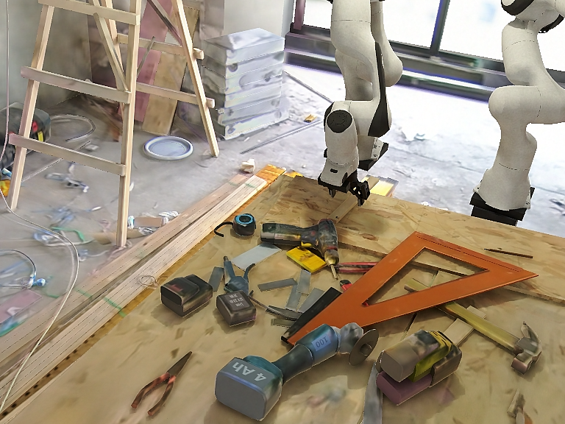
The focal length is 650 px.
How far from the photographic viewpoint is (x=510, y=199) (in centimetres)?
204.8

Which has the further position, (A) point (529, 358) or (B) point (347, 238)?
(B) point (347, 238)

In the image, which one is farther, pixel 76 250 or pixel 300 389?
pixel 76 250

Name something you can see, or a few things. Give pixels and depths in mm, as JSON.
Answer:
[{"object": "grey metal strip", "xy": [268, 286], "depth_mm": 1657}, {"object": "orange triangle square", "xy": [480, 282], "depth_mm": 1680}, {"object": "ladder", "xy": [108, 36], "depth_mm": 2878}, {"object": "teal angle grinder", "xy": [255, 379], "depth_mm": 1282}]

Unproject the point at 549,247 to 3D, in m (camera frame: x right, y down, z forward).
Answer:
(0.775, 0.104, 1.880)

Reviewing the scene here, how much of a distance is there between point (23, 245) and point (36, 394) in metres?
1.004

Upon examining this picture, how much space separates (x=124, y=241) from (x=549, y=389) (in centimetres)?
215.0

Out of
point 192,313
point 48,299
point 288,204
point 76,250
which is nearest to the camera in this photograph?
point 192,313

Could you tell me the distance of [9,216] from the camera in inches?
127.03

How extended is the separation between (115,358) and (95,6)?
1.939 m

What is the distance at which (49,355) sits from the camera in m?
2.399

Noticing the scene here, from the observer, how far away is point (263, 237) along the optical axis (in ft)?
5.907

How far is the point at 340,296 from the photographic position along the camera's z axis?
5.327 feet

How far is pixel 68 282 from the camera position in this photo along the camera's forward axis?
2.838 m

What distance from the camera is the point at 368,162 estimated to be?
2.243 m

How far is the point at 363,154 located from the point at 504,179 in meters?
0.477

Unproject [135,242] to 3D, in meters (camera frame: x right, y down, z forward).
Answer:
(-0.709, 0.148, 3.126)

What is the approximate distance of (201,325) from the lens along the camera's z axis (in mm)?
1517
